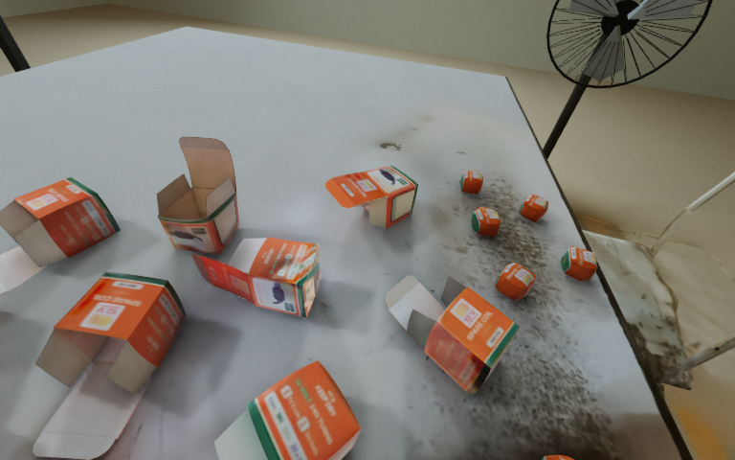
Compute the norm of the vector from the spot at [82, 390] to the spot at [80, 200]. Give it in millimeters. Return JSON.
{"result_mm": 179}
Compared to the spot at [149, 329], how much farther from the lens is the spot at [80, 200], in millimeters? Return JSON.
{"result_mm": 73}
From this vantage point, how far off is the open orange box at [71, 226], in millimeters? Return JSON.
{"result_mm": 302}
